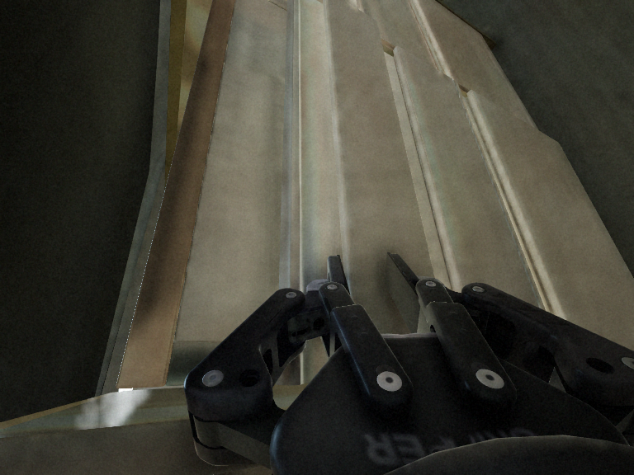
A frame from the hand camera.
find the forward offset of point column 317, row 101 from the fingertips along the gripper's pointing direction
11.3 centimeters
fingertips—point column 631, row 312 distance?
43.3 centimeters
How far ahead of your fingertips is point column 243, row 52, counting only the way the gripper faces?
13.6 centimeters
up or down in the picture so the gripper points at point column 243, row 52
up
